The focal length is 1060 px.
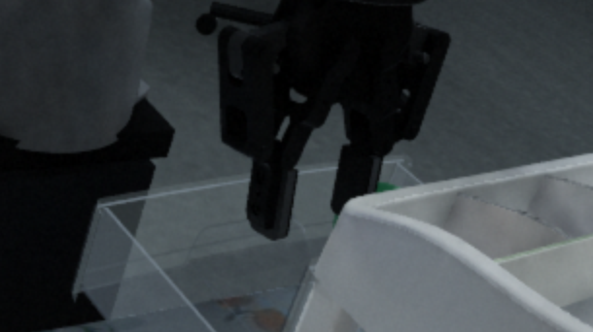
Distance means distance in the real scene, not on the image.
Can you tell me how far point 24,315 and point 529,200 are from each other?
449mm

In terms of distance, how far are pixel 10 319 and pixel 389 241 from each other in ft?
1.615

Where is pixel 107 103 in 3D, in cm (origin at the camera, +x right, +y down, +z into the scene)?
(-12.8, -4.2, 71.7)

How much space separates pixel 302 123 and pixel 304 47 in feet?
0.119

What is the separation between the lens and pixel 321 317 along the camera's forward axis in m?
0.369

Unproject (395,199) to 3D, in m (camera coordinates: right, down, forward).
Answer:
(0.035, 0.012, 0.375)

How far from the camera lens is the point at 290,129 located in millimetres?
494

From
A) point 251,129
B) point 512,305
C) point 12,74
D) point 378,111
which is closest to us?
point 512,305

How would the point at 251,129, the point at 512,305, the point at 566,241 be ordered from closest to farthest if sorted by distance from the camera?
the point at 512,305 → the point at 566,241 → the point at 251,129

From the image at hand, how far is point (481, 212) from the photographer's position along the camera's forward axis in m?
0.394

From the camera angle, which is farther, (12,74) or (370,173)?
(12,74)

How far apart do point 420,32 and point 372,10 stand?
49 millimetres

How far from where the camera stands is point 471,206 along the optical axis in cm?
39.8

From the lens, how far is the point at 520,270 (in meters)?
0.351

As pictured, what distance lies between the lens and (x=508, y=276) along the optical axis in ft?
1.032

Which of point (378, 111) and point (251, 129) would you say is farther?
point (378, 111)

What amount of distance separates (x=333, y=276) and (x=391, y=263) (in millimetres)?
28

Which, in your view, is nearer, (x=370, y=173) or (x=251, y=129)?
(x=251, y=129)

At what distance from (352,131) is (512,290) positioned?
25.1 cm

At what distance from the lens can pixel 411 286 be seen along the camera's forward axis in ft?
1.103

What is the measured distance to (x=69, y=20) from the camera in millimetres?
665

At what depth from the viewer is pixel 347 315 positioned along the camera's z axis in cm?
36.5

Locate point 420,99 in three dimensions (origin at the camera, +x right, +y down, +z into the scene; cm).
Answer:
(6.4, -3.4, 54.9)
